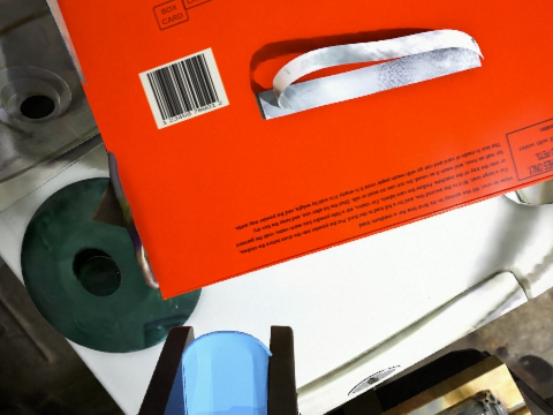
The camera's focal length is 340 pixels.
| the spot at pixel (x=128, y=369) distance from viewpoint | 0.49 m |
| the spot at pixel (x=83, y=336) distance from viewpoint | 0.47 m |
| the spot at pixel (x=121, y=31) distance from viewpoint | 0.17 m |
